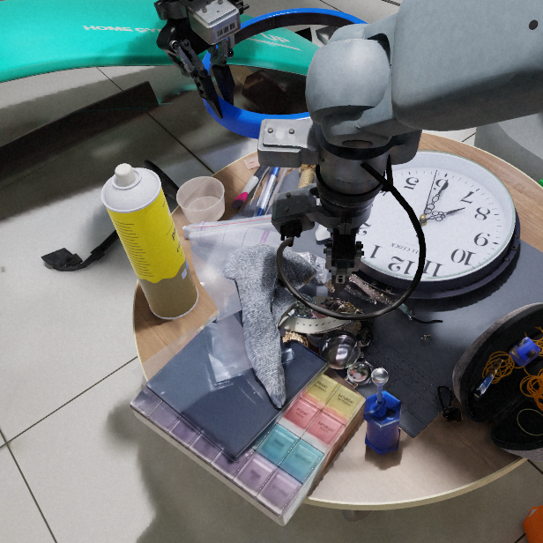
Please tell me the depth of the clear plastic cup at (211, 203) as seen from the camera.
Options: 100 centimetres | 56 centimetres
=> 100 centimetres
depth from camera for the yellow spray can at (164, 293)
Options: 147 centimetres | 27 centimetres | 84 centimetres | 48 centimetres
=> 84 centimetres
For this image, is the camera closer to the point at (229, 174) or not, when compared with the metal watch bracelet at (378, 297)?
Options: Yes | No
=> No
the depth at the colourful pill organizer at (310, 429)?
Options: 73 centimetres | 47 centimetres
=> 73 centimetres
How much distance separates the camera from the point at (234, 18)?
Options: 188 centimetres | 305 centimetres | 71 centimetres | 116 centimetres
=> 71 centimetres
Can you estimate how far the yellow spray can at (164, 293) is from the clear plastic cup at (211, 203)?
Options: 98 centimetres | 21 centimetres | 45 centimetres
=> 21 centimetres
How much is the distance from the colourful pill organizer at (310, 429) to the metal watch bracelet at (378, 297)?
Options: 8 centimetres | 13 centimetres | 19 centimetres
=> 19 centimetres
